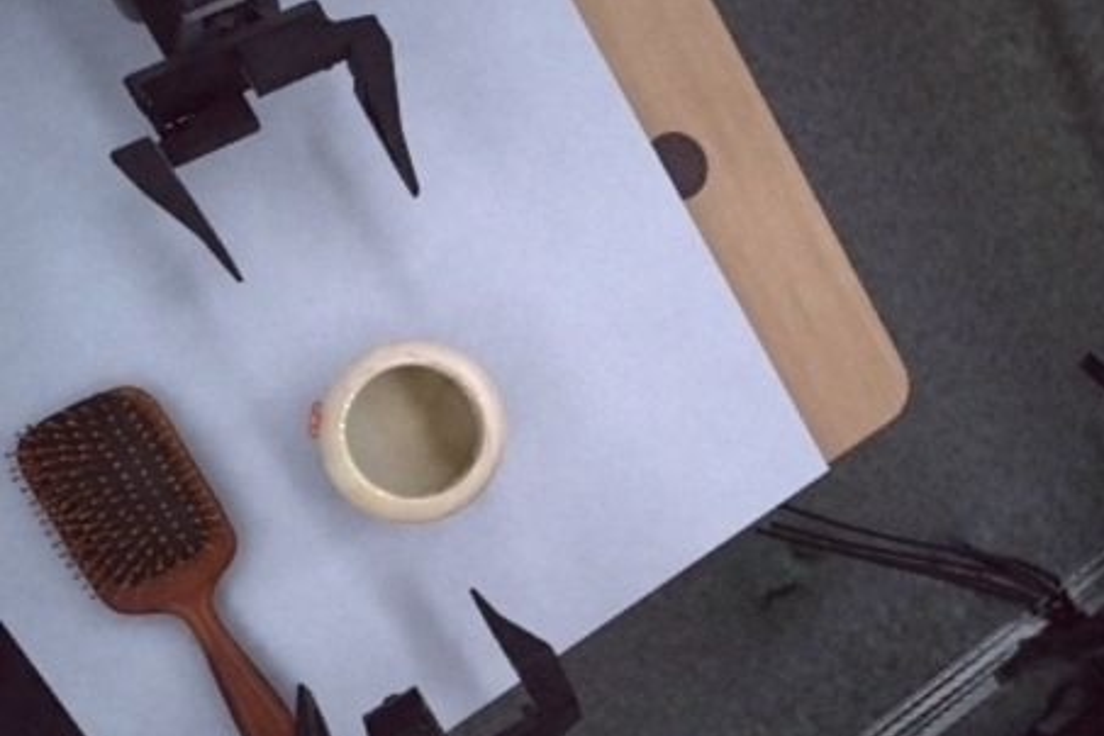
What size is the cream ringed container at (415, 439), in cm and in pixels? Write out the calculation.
Actual size: about 10.3 cm
Edges: (345, 496), (477, 364)
Apparent size = sqrt((477 - 345)^2 + (496 - 364)^2) = 187 px
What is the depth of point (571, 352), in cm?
63.2
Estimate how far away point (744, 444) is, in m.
0.667
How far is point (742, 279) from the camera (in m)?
0.687
